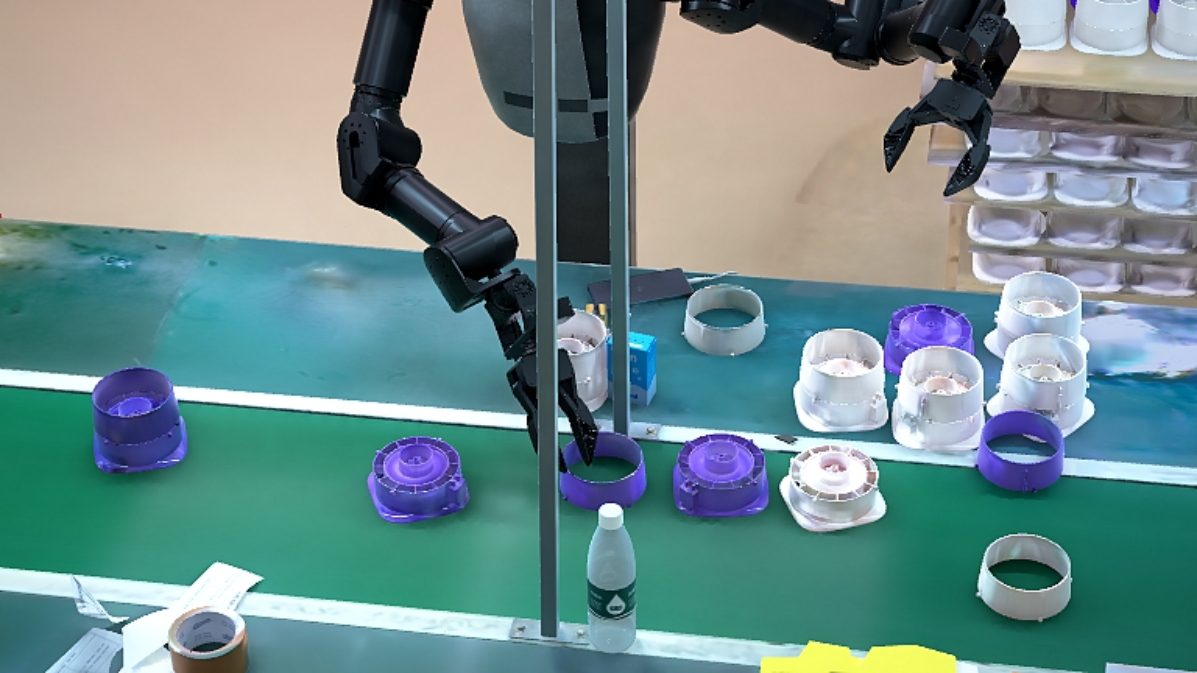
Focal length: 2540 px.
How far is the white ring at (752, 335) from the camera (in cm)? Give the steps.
Actual size ≈ 13.0 cm
Edges: (685, 312), (766, 328)
Size in pixels = √((766 − 685)² + (328 − 312)²) = 83 px
Depth = focal length × actual size ÷ size in pixels = 2540 × 13.0 ÷ 83 = 397.8 cm
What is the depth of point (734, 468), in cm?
364.8
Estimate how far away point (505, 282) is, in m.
3.66
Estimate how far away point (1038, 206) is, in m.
4.63
